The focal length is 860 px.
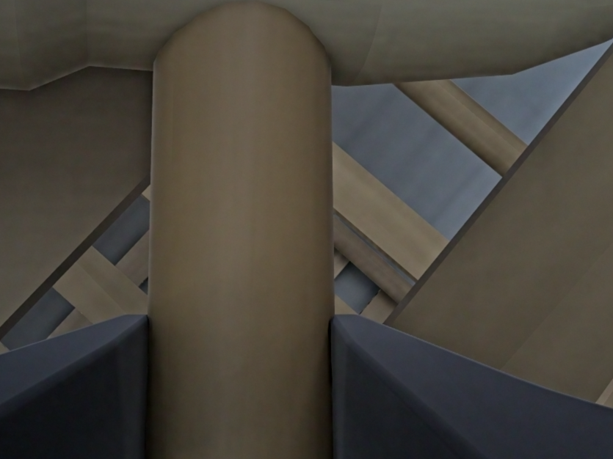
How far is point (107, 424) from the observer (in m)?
0.051

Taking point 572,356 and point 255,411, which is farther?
point 572,356

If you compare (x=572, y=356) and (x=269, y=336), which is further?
(x=572, y=356)

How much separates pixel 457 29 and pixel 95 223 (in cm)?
4.3

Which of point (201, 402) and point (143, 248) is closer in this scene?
point (201, 402)

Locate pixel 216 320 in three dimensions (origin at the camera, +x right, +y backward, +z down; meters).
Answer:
(-0.007, -0.062, 0.007)

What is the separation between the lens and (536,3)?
7.2 centimetres

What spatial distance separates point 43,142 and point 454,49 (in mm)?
45

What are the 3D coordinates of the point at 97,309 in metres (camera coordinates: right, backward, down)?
(-0.084, -0.339, 0.032)

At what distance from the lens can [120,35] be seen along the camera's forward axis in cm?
6.7

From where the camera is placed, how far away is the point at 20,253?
0.089m

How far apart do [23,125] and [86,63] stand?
23 mm

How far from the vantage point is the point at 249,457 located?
6.1 cm

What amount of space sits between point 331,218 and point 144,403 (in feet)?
0.068

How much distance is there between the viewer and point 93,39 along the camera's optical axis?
0.068m

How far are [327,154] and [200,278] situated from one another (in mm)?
15

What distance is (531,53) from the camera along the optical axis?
76mm

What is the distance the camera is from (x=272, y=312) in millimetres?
63

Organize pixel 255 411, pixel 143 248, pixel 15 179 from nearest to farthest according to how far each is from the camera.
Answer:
pixel 255 411 → pixel 15 179 → pixel 143 248

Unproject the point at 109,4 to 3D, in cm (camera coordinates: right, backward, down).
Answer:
(-1.5, -6.5, -1.7)

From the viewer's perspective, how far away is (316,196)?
67 mm

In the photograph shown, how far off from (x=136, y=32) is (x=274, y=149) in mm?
15

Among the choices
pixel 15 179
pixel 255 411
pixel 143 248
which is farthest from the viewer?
pixel 143 248
